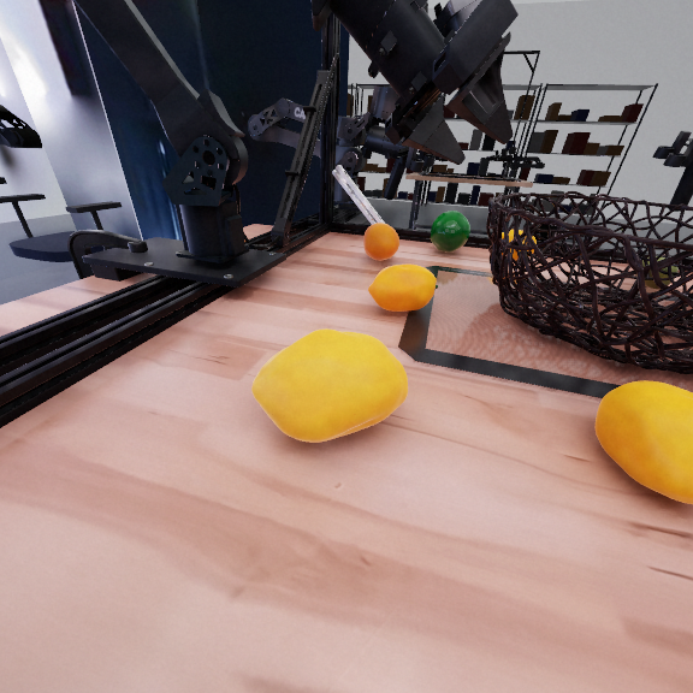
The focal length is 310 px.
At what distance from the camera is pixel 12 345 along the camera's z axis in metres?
0.230

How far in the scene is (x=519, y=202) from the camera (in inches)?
16.19

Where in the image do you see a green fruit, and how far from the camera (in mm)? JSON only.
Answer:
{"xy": [446, 229], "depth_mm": 556}

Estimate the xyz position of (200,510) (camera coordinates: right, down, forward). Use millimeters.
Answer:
(-71, 80, 148)

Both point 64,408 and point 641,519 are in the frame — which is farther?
point 64,408

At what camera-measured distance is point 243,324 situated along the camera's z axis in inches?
12.41

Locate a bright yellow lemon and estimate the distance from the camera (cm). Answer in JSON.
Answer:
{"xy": [307, 400], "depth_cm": 15.4}

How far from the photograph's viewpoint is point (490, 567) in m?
0.133

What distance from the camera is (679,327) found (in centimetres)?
33.8

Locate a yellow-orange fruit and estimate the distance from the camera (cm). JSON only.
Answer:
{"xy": [375, 235], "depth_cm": 49.3}

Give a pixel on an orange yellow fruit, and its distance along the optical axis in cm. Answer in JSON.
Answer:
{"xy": [398, 280], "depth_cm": 32.4}

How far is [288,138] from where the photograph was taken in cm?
84.8

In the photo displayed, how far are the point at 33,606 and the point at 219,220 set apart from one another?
13.44 inches

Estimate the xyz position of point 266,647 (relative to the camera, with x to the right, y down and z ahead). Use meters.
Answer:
(-0.028, 0.107, 0.107)

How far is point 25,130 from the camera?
973 millimetres

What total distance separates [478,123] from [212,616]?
402 mm

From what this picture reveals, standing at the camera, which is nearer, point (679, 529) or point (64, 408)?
point (679, 529)

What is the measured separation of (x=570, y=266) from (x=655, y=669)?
451mm

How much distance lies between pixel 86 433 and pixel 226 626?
5.67 inches

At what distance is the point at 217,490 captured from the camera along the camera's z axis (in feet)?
0.518

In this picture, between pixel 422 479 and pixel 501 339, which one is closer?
pixel 422 479
